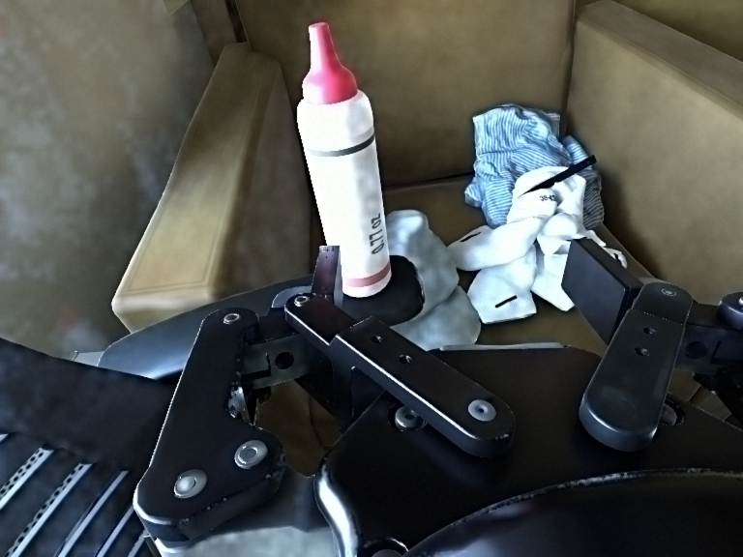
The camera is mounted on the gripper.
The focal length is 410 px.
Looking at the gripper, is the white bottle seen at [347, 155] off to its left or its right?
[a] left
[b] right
a
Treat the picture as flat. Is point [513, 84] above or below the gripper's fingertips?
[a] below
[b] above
b
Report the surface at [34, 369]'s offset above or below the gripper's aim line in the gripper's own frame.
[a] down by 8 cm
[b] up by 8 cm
a
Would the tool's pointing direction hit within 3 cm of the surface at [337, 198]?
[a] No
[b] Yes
a
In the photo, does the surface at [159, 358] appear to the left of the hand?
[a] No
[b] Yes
b
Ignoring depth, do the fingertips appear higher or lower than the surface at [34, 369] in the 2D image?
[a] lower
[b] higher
b
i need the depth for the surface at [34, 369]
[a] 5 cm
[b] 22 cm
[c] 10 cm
b
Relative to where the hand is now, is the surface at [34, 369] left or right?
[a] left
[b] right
a
